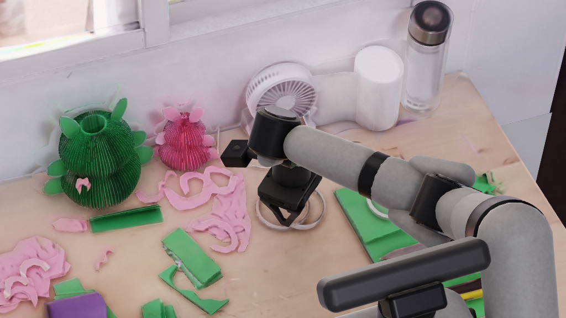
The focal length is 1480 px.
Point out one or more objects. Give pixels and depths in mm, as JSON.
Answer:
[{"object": "pink pleated paper animal", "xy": [197, 149], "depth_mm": 2343}, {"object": "green pleated paper animal", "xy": [97, 165], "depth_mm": 2238}, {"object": "thin grey-white ring", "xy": [321, 217], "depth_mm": 2294}]

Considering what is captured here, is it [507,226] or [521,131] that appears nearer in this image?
[507,226]

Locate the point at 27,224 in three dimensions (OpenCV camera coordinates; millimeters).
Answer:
(-393, 101, 2285)

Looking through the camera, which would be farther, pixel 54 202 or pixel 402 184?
pixel 54 202

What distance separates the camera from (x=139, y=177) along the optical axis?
2.323 meters

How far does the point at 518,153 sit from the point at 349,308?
1373mm

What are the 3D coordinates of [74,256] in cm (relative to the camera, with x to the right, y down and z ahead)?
(-31.6, 14.8, 224.7)

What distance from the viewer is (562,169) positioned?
116.10 inches

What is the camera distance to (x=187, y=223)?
2291mm

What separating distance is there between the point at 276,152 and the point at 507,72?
27.86 inches

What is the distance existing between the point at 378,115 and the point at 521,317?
82.2cm

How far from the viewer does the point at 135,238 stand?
2.271 m

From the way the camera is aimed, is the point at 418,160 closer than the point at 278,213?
Yes

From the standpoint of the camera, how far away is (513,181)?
2355 mm

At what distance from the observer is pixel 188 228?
228.2 cm

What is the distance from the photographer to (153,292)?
7.242 feet

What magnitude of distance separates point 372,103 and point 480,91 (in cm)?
30.8

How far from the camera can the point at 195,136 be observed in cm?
232.5
